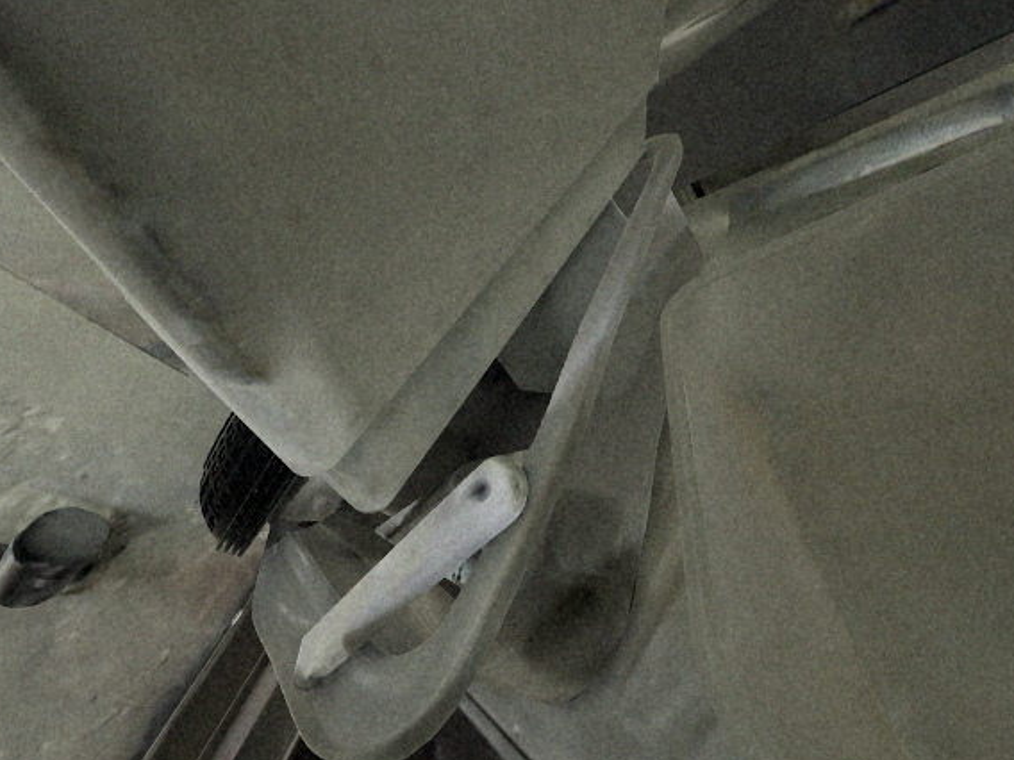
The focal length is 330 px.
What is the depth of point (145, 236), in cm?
5.4
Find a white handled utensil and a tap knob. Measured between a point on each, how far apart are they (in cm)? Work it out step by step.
White handled utensil: pixel (390, 589), depth ≈ 11.1 cm
Tap knob: pixel (40, 566), depth ≈ 19.6 cm
Difference in the image plane ≈ 23.1 cm
Depth difference = 19.6 - 11.1 = 8.5 cm
Straight-line distance = sqrt(difference in the image plane^2 + depth difference^2) = sqrt(23.1^2 + 8.5^2) = 24.6 cm
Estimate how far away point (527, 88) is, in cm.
11.7
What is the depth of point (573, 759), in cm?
13.6
